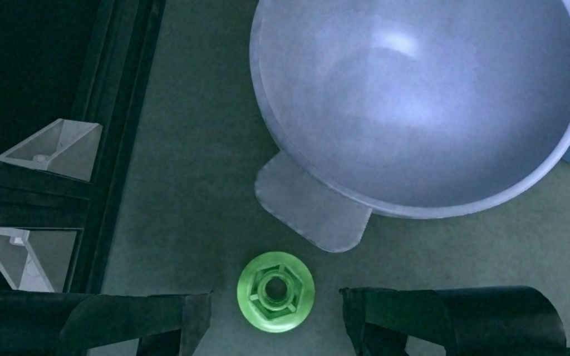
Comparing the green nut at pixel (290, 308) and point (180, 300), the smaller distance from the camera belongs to point (180, 300).
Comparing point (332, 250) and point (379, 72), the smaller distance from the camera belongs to point (332, 250).
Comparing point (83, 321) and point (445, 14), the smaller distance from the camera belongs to point (83, 321).
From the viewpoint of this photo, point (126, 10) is 158 mm away.
